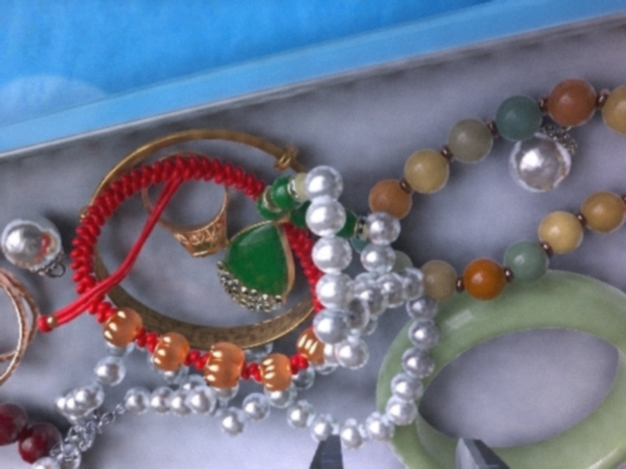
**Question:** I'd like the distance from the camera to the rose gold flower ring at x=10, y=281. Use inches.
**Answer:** 6.7 in

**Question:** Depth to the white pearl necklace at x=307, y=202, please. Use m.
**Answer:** 0.154 m

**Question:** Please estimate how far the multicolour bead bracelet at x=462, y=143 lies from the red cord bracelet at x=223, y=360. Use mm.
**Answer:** 76 mm

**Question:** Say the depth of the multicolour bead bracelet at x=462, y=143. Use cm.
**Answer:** 14.5 cm

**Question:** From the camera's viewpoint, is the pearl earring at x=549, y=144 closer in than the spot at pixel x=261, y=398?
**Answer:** Yes

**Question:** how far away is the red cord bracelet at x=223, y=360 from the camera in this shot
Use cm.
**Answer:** 15.6 cm

